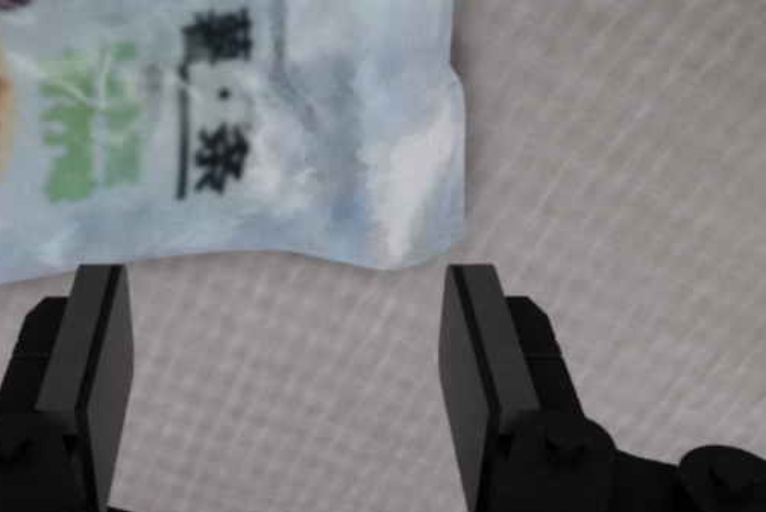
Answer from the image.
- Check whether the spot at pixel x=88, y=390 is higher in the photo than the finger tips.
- no
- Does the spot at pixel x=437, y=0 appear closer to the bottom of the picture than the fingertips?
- no
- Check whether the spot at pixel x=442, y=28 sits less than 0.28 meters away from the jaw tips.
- yes
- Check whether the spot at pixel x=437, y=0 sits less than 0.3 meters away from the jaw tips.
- yes
